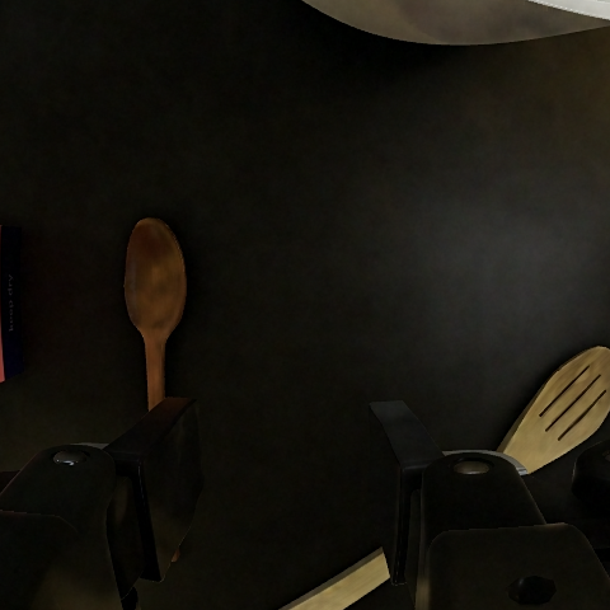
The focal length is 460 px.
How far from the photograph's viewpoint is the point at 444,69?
246 millimetres

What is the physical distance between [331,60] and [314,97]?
2.6 cm

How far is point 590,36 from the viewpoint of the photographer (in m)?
0.24

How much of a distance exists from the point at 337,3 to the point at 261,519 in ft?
0.95

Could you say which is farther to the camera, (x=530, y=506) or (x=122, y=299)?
(x=122, y=299)

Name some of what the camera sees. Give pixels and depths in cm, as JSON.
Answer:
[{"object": "slotted wooden utensil", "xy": [589, 378], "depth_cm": 26.1}, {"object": "brown wooden spoon", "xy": [146, 259], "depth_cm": 25.3}]

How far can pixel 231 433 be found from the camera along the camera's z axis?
270mm

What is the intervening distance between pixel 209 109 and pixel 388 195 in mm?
117

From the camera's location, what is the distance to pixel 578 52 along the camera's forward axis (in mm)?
244

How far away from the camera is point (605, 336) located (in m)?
0.27

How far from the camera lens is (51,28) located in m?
0.24

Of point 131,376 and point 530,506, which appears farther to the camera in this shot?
point 131,376

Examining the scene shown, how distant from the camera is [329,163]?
0.25 m

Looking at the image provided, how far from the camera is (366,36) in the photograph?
0.798ft

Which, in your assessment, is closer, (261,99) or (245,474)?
(261,99)

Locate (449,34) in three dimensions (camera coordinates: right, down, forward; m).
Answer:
(0.059, -0.107, 0.156)

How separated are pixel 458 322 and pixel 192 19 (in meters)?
0.25

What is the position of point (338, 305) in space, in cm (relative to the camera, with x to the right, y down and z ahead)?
(1.9, 0.0, 26.2)
